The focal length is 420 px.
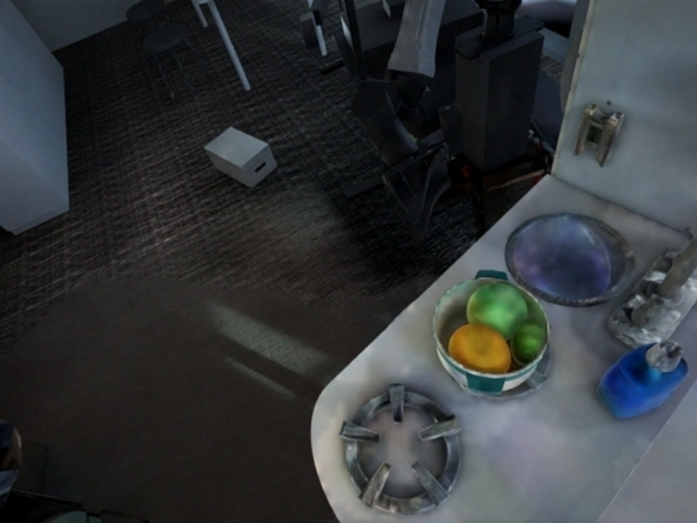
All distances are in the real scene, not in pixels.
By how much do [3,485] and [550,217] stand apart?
1.905 m

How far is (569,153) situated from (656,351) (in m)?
0.358

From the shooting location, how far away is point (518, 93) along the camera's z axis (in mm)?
1037

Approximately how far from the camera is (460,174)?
121.3 cm

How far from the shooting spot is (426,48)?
0.662 meters

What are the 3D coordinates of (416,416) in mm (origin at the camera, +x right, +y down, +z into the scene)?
(82, 187, 513)

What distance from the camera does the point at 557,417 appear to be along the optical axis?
0.481 m

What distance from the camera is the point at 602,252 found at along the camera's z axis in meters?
0.627

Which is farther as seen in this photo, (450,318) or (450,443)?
(450,318)

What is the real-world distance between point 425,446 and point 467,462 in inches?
1.93

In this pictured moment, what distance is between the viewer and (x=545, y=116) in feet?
4.250

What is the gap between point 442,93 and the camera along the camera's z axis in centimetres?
145.3

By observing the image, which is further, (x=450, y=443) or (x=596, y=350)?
(x=596, y=350)

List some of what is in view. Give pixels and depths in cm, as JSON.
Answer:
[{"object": "sink basin", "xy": [581, 248], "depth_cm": 65.0}, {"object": "small green toy", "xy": [527, 329], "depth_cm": 44.6}, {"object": "blue detergent bottle", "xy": [629, 385], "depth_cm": 41.5}]

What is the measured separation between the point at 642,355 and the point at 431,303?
256 mm

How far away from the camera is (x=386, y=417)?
20.45 inches

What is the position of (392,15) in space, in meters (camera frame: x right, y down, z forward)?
(0.172, -0.959, 1.657)

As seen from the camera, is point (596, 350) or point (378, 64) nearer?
point (596, 350)
